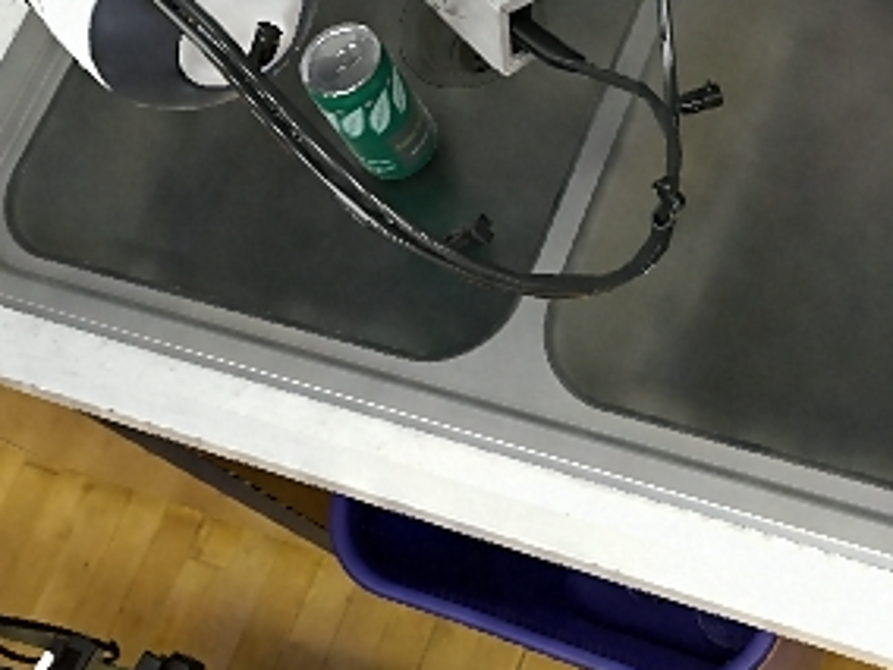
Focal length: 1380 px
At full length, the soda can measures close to 11.0 cm.
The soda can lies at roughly 86.0 cm from the camera.
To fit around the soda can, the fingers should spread 5.6 cm.
